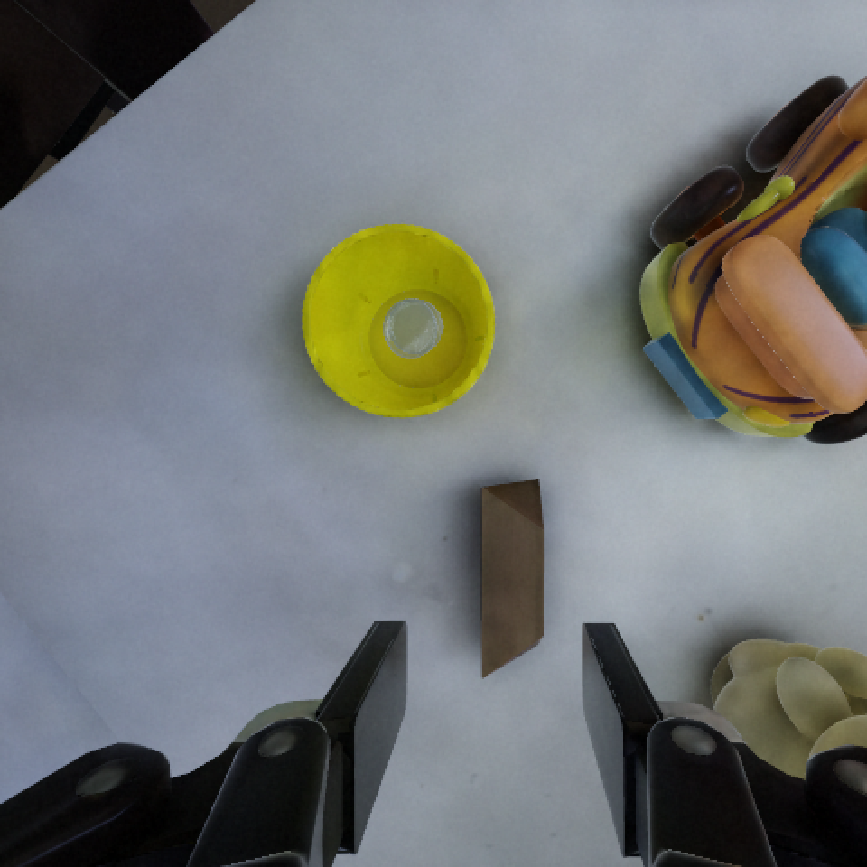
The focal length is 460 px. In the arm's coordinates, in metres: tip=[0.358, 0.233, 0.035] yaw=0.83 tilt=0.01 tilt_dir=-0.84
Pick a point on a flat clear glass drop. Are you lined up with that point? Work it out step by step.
Flat clear glass drop: pixel (416, 336)
Spot straight below the gripper: (495, 588)
Offset right in the image ≈ -0.027 m
Offset up in the image ≈ 0.084 m
Image right, in the arm's axes = (cos(yaw), sin(yaw)) = (cos(0.83), sin(0.83)) = (0.675, 0.738)
Image up, in the arm's axes = (-sin(yaw), cos(yaw)) = (-0.738, 0.675)
Move = offset right * image right + offset up * image up = -0.027 * (0.675, 0.738) + 0.084 * (-0.738, 0.675) = (-0.080, 0.037) m
Target = tip + move = (0.358, 0.233) + (-0.080, 0.037) = (0.278, 0.270) m
Length of the move = sqrt((-0.080)^2 + 0.037^2) = 0.088 m
Lined up (within 0.02 m)? 0.088 >= 0.02, so no
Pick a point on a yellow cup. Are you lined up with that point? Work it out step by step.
Yellow cup: pixel (463, 298)
Spot straight below the gripper: (495, 588)
Offset right in the image ≈ -0.012 m
Offset up in the image ≈ 0.100 m
Image right, in the arm's axes = (cos(yaw), sin(yaw)) = (cos(0.83), sin(0.83)) = (0.675, 0.738)
Image up, in the arm's axes = (-sin(yaw), cos(yaw)) = (-0.738, 0.675)
Move = offset right * image right + offset up * image up = -0.012 * (0.675, 0.738) + 0.100 * (-0.738, 0.675) = (-0.082, 0.059) m
Target = tip + move = (0.358, 0.233) + (-0.082, 0.059) = (0.276, 0.292) m
Length of the move = sqrt((-0.082)^2 + 0.059^2) = 0.101 m
Lined up (within 0.02 m)? 0.101 >= 0.02, so no
